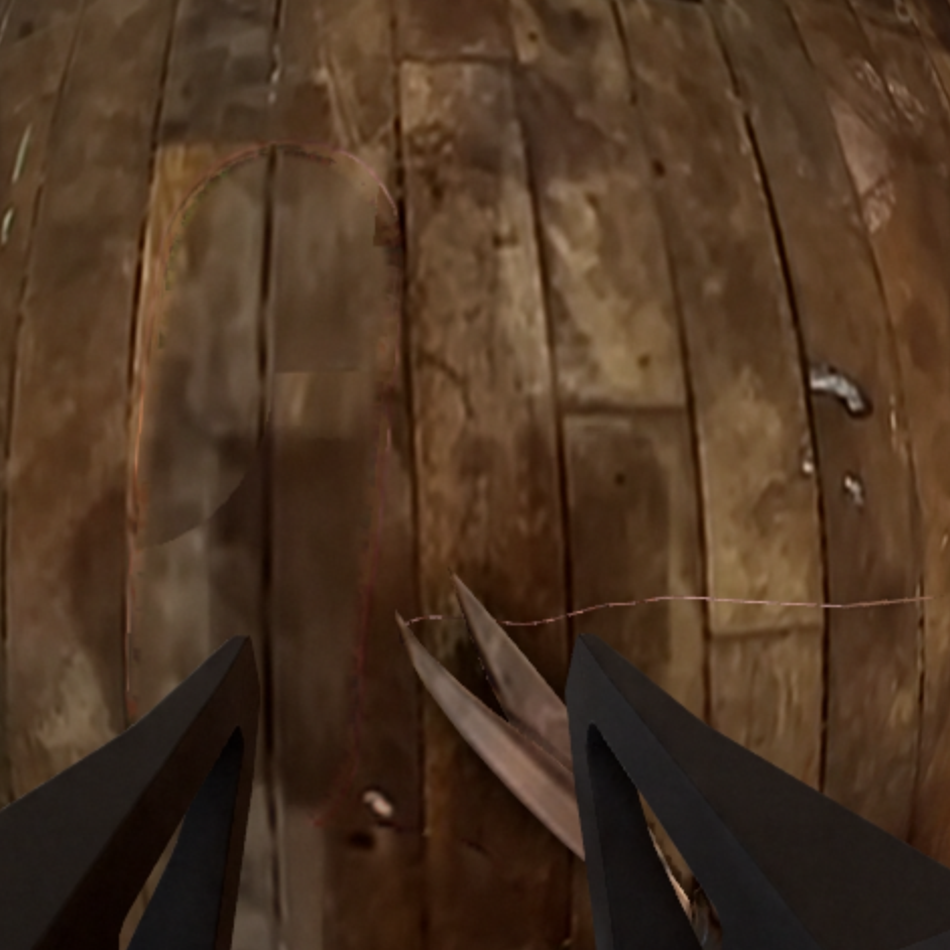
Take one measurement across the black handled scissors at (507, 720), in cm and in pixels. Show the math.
Physical span ≈ 2.2 cm
Opposite edges: (474, 748), (550, 686)
Span in the image = √((550 - 474)² + (748 - 686)²) = 98 px
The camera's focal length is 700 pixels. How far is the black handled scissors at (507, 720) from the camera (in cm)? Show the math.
Depth = focal length × physical span / span in the image = 700 × 2.2 / 98 = 15.7 cm
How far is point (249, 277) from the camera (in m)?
0.170
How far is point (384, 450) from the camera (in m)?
0.163
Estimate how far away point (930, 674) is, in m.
0.151
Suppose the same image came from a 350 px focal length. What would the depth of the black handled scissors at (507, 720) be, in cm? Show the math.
Depth = focal length × physical span / span in the image = 350 × 2.2 / 98 = 7.9 cm
